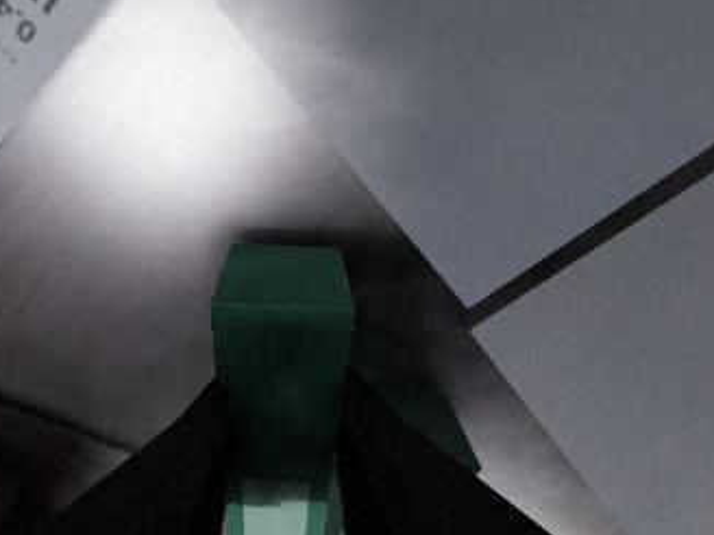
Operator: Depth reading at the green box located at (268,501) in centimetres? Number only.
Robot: 11.2
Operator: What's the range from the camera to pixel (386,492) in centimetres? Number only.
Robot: 6.4
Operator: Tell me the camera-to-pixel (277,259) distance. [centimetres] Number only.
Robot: 9.9
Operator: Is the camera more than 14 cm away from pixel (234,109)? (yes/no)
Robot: no
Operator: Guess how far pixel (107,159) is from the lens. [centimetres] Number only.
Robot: 9.3
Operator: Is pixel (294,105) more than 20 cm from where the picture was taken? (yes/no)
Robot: no
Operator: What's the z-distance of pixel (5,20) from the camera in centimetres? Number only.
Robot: 7.3
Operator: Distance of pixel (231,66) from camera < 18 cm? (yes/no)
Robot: yes
